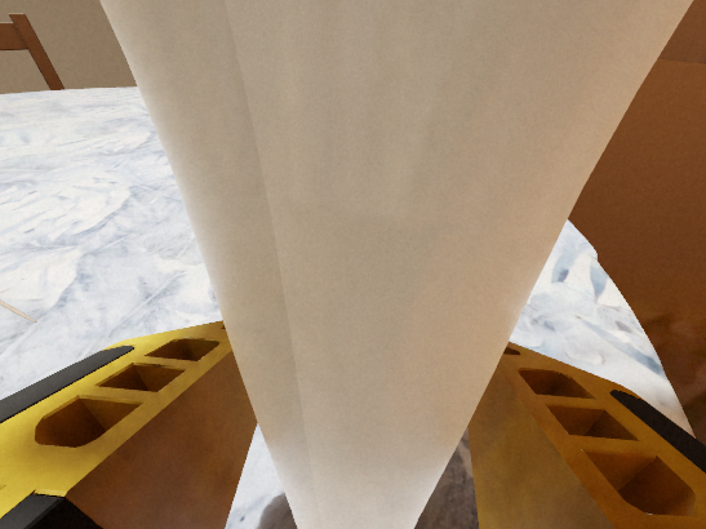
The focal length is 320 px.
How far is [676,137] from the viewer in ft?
1.937

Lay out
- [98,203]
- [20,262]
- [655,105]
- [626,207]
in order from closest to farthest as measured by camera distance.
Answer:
1. [20,262]
2. [98,203]
3. [655,105]
4. [626,207]

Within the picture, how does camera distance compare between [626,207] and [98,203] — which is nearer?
[98,203]

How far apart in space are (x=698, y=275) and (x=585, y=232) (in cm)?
23.2

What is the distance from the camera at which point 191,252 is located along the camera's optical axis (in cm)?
27.9

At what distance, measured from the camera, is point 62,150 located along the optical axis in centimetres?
46.4

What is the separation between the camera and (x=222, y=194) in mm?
28

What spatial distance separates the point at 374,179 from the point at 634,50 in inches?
0.76

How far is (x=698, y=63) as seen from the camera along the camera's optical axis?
53.6cm

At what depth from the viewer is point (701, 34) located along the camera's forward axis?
0.523 metres

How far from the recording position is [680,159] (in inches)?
23.50

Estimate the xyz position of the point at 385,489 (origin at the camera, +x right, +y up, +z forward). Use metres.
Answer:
(0.007, -0.045, 0.061)

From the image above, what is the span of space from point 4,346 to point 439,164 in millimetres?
292

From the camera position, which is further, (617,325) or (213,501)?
(617,325)

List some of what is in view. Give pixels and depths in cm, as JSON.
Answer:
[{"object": "chair", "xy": [9, 38], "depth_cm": 95.0}]

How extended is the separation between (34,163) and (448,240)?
1.929 ft

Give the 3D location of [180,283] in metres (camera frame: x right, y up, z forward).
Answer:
(-0.131, -0.015, 0.249)

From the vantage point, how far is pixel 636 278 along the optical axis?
28.73 inches
